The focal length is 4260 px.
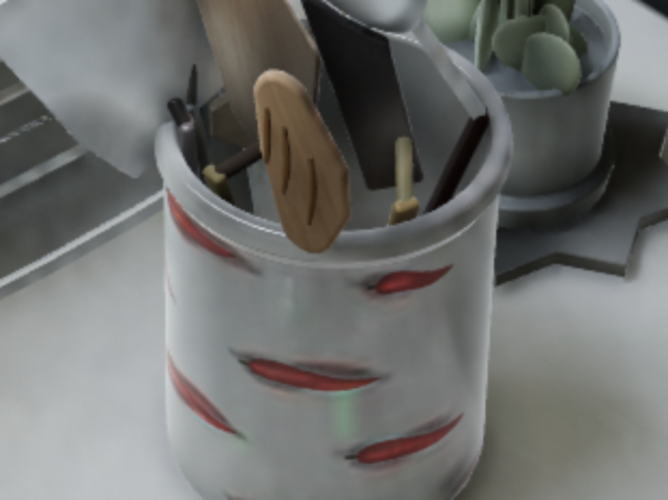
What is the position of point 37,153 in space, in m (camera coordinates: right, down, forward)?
(-0.137, -0.045, 1.967)

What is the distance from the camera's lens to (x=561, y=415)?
6.057 feet

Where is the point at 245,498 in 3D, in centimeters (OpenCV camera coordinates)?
(-3.7, 10.4, 177.6)

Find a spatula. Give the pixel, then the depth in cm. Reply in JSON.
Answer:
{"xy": [132, 16], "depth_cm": 167.5}

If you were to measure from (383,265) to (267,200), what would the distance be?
113mm

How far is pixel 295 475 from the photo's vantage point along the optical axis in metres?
1.76

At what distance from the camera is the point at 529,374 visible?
1865mm

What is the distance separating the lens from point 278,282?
168.8 centimetres

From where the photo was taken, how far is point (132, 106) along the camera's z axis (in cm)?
170.1

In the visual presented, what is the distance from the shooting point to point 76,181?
1953 millimetres

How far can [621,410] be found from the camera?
1849 mm

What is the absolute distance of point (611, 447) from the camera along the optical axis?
1.83m

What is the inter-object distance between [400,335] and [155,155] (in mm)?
123

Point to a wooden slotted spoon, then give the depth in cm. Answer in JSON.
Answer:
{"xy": [308, 151], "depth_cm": 160.5}
